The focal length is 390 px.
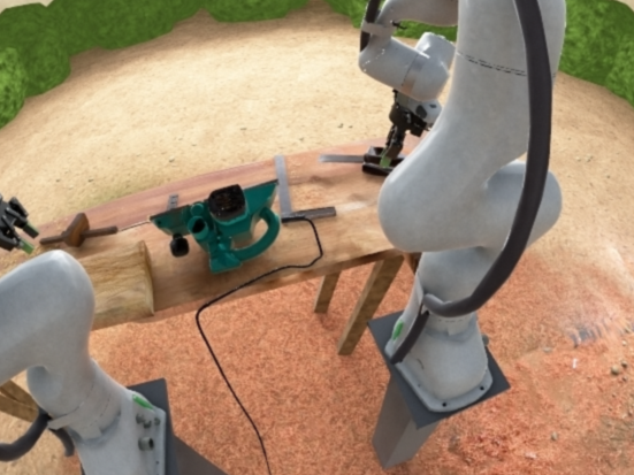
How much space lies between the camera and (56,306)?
34.8 centimetres

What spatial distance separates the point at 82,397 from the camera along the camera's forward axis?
429 mm

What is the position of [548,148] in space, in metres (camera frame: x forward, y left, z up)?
(0.252, -0.172, 0.071)

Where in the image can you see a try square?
(318, 212)

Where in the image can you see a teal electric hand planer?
(229, 209)

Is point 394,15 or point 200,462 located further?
point 200,462

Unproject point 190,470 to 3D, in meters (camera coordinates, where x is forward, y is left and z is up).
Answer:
(0.712, 0.289, -0.503)

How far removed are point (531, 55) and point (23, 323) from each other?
527mm

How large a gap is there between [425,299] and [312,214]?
0.487 metres

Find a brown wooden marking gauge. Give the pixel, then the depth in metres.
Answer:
(81, 228), 0.936 metres

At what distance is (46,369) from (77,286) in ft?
0.456

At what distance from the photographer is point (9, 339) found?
1.042 feet

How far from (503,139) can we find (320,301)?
1298 mm

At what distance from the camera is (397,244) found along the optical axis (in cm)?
44.7

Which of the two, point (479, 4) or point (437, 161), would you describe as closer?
point (479, 4)

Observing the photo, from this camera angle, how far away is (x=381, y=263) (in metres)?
1.062

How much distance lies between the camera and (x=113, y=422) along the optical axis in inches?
19.40

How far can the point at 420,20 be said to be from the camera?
0.527 m

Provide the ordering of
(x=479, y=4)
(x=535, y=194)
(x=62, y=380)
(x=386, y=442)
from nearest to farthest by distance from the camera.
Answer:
(x=535, y=194)
(x=479, y=4)
(x=62, y=380)
(x=386, y=442)

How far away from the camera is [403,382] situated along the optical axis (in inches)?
25.25
